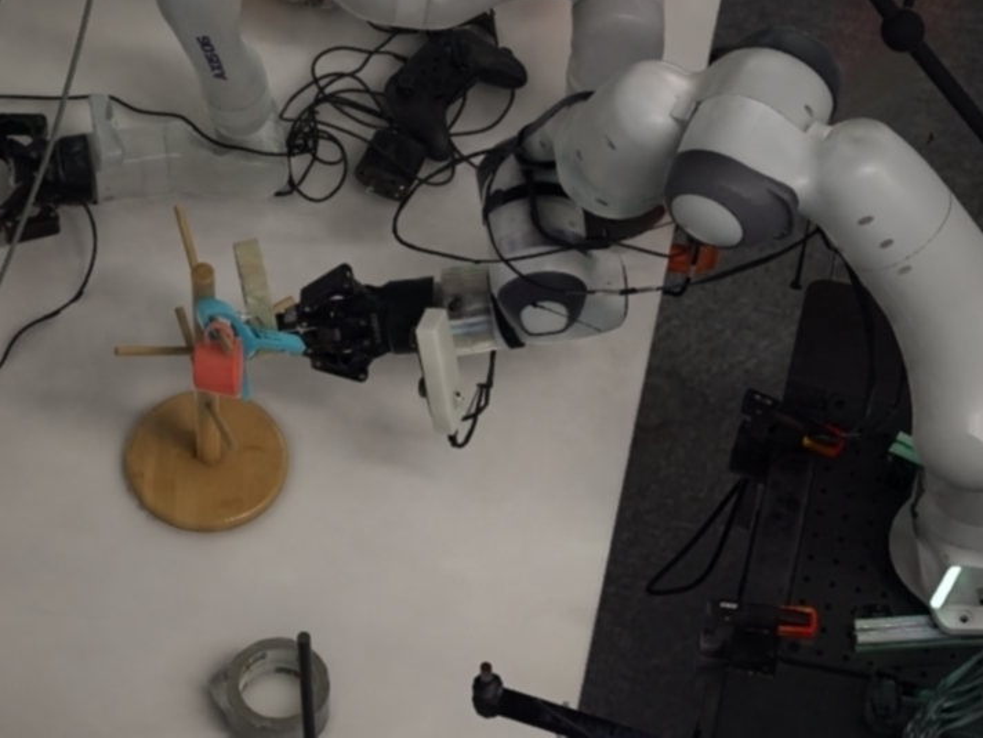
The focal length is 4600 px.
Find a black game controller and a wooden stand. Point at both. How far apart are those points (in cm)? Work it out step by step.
Black game controller: at (427, 76), depth ~ 484.2 cm
Wooden stand: at (171, 453), depth ~ 463.0 cm
Offset across the image ~ 47.1 cm
Depth offset = 484.2 - 463.0 = 21.2 cm
Straight-line distance = sqrt(offset across the image**2 + depth offset**2) = sqrt(47.1**2 + 21.2**2) = 51.7 cm
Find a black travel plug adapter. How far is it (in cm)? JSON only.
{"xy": [369, 170], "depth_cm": 478.4}
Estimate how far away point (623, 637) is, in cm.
537.7
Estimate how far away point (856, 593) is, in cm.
445.5
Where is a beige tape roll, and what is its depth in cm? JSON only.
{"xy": [260, 299], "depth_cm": 441.0}
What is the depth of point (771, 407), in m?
4.528
